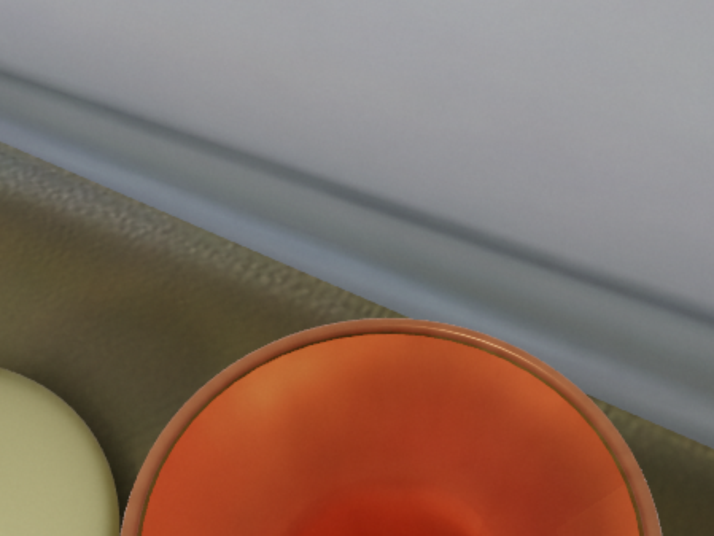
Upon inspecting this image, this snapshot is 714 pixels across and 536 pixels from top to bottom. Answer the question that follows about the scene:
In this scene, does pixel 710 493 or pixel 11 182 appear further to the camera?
pixel 11 182

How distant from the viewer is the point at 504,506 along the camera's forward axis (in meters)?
0.078

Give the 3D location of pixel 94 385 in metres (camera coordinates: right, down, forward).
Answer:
(-0.047, 0.021, 0.196)

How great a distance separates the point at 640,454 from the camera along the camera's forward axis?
0.183 meters

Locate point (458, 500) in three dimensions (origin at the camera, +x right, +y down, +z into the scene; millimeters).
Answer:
(7, 17, 80)

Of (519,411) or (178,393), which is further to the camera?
(178,393)

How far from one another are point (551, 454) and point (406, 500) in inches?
0.49

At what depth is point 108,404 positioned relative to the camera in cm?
19.3

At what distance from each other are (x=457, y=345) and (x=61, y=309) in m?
0.143

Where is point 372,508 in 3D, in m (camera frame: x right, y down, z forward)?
(0.001, 0.018, 0.083)

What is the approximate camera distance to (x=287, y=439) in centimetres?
8.0

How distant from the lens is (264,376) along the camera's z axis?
0.079 metres

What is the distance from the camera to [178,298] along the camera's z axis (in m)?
0.208

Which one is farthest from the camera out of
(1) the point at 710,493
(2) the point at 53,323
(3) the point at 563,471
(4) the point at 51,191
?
(4) the point at 51,191

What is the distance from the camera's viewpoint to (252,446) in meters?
0.078

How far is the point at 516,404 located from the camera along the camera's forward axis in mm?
78

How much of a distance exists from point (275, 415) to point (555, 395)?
0.78 inches

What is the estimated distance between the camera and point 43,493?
0.166m

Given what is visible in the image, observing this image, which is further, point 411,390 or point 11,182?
point 11,182

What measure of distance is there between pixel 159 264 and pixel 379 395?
0.456 feet

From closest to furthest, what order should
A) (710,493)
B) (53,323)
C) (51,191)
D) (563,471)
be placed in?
1. (563,471)
2. (710,493)
3. (53,323)
4. (51,191)
